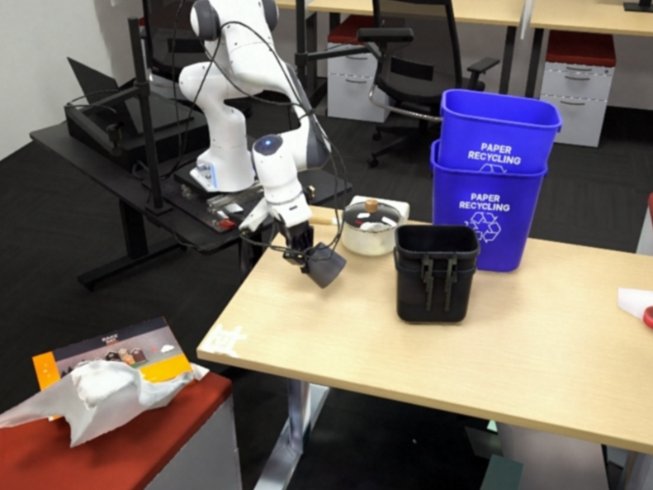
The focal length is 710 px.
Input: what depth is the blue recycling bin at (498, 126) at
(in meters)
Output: 1.69 m.
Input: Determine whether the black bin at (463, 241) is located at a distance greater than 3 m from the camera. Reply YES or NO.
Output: NO.
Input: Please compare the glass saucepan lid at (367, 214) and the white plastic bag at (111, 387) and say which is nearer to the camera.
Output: The white plastic bag.
